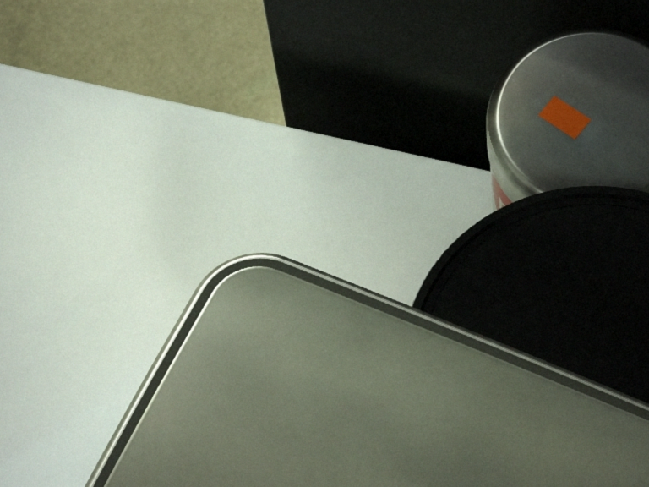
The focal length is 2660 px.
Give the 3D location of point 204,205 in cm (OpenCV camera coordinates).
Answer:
(-5.9, -1.9, 131.9)

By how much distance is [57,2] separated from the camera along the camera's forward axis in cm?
236.8

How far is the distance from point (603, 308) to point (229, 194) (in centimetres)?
27.9

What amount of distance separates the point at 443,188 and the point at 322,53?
3.52 inches

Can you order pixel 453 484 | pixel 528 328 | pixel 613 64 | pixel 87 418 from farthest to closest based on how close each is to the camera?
pixel 87 418, pixel 613 64, pixel 528 328, pixel 453 484

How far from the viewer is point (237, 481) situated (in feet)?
2.854

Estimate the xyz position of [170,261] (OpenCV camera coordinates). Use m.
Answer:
(-0.076, 0.009, 1.308)

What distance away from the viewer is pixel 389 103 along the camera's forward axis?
1.329 meters

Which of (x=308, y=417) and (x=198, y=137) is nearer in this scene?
(x=308, y=417)

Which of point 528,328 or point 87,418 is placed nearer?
point 528,328

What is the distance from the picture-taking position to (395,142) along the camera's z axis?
136.6 cm

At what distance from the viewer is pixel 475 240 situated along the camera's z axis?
111.9 centimetres

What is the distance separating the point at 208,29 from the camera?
2.344 m

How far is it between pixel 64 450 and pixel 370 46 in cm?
24.2

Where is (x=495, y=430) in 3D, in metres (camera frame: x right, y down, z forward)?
(0.056, 0.061, 0.870)

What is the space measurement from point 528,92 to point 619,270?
10.5 cm

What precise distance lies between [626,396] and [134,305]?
1.533ft

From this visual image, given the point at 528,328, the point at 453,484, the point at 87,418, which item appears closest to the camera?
the point at 453,484

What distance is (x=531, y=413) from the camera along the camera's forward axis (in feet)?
2.860

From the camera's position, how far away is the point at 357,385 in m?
0.881

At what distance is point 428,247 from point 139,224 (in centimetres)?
14.3

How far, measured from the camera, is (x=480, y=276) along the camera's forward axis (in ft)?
3.643

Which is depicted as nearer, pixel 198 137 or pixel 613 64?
pixel 613 64
